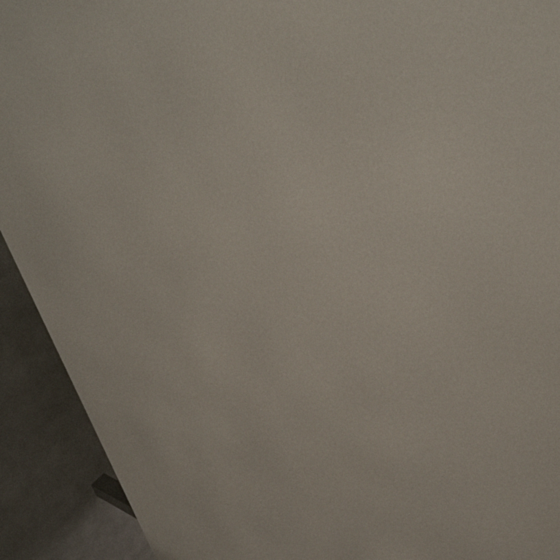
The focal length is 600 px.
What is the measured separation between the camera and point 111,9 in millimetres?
667

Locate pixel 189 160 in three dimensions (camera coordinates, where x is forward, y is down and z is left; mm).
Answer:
(721, -143, 109)

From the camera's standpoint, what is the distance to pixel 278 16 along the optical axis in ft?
1.812

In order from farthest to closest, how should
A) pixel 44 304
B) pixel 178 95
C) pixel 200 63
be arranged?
pixel 44 304 > pixel 178 95 > pixel 200 63

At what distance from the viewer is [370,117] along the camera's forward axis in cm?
55.1

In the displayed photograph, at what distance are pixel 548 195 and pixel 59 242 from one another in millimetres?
782

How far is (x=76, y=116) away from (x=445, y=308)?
539 millimetres

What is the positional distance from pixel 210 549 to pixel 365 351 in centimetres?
83.8

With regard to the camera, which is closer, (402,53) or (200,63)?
(402,53)

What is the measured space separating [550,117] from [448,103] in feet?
0.267

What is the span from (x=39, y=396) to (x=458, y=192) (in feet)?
4.453

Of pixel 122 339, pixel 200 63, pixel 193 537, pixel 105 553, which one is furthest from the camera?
pixel 105 553

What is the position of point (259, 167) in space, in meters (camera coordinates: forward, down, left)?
(0.662, -0.124, 0.023)

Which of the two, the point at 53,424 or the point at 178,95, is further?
the point at 53,424

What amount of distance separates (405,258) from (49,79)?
0.530 m

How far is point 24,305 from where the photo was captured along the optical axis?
1.504 m

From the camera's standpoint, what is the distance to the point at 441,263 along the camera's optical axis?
1.933 feet

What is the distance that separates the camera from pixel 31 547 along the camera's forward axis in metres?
1.627

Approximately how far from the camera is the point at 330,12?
52.1 cm

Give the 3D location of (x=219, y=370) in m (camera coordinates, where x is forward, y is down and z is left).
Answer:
(0.927, 0.140, 0.094)

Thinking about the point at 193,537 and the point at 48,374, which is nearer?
the point at 193,537

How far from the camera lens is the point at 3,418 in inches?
59.17

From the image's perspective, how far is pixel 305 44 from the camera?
552 mm
